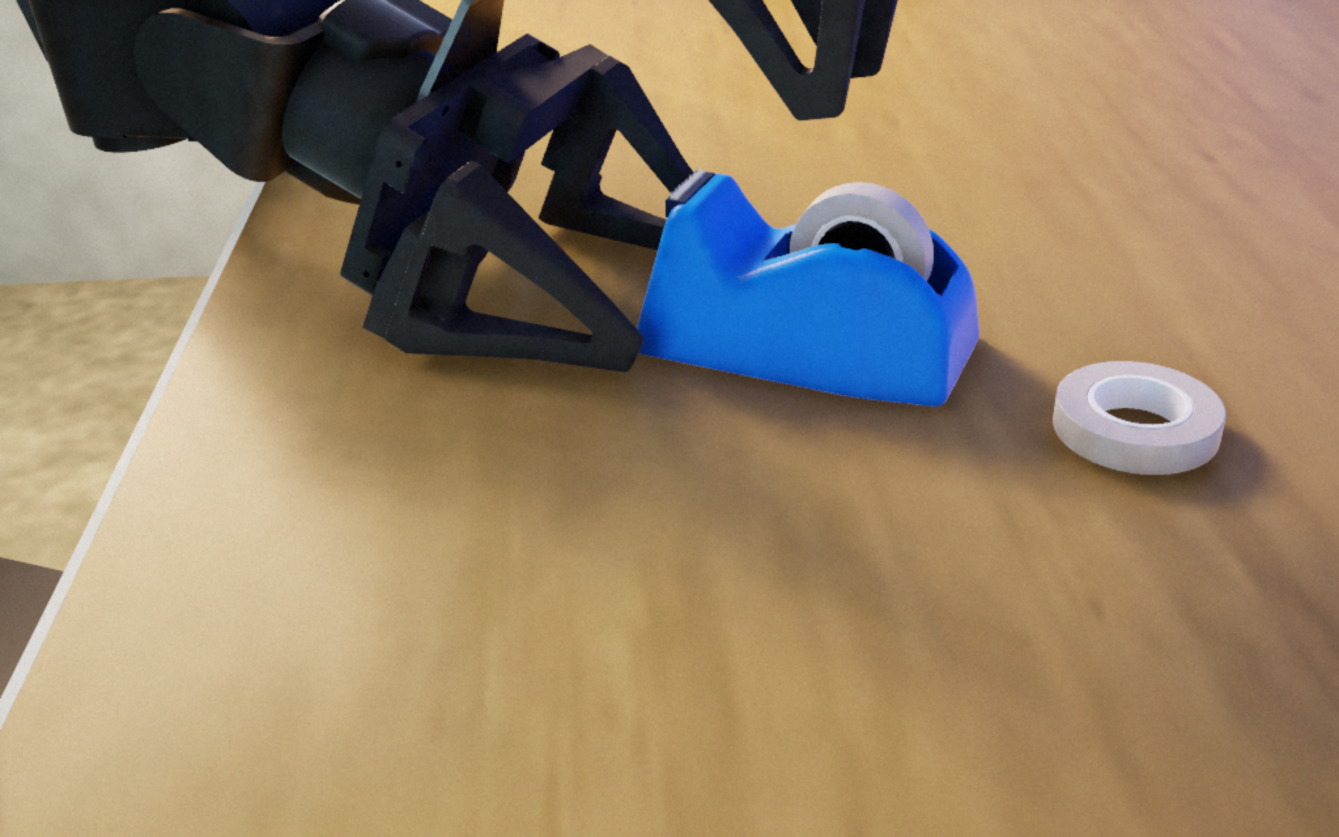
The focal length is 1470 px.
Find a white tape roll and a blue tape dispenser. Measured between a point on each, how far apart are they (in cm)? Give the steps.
White tape roll: at (1091, 442), depth ≈ 42.5 cm
Blue tape dispenser: at (815, 324), depth ≈ 45.9 cm
Difference across the image ≈ 8.5 cm
Depth difference = 45.9 - 42.5 = 3.4 cm
Straight-line distance = √(difference across the image² + depth difference²) = √(8.5² + 3.4²) = 9.2 cm
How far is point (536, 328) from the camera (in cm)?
47.7
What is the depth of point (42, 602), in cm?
121.6
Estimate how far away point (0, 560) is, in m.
1.265
